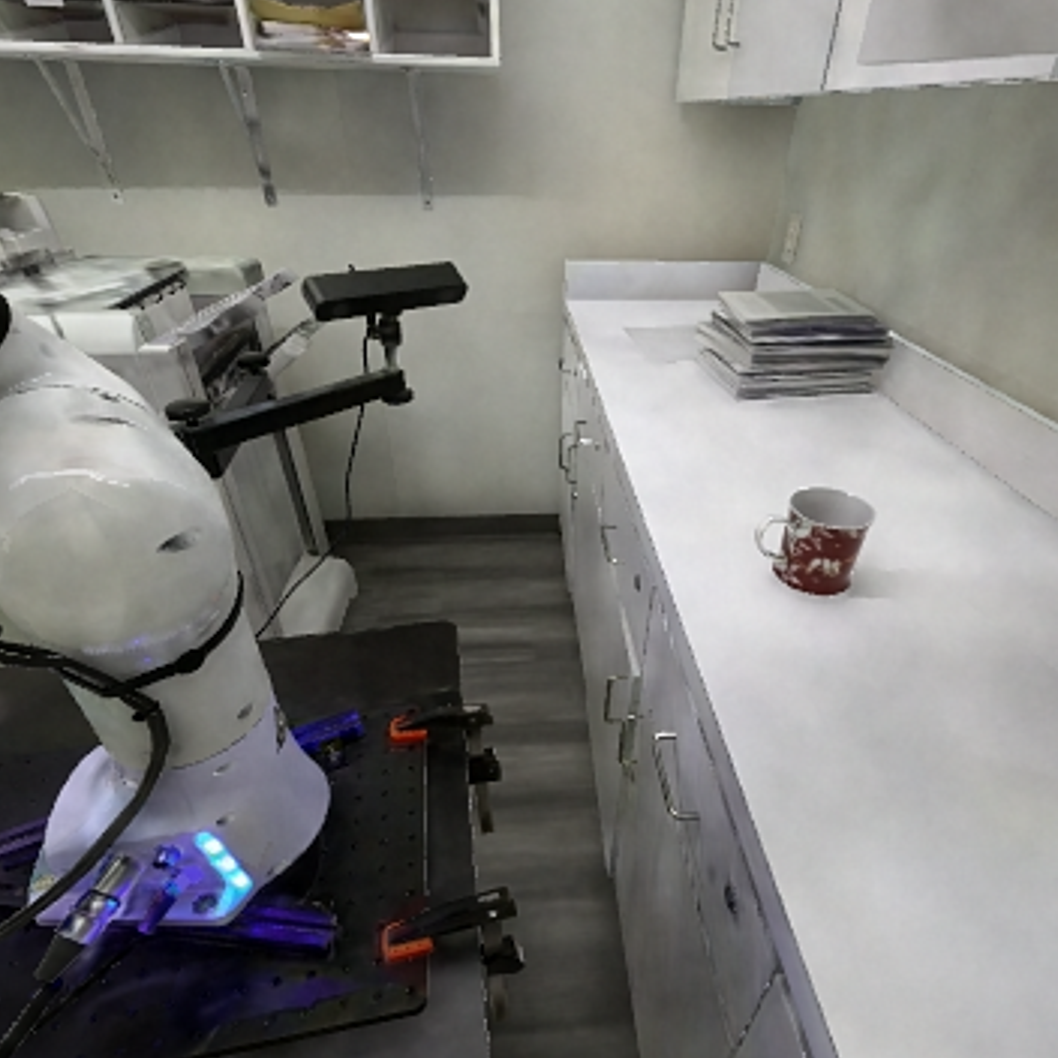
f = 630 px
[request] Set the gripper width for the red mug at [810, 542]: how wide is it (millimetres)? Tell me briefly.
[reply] Approximately 114 mm.
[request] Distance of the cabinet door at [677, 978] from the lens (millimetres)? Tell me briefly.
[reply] Maybe 731 mm.
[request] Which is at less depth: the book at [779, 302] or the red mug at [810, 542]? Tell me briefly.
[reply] The red mug, by the look of it.
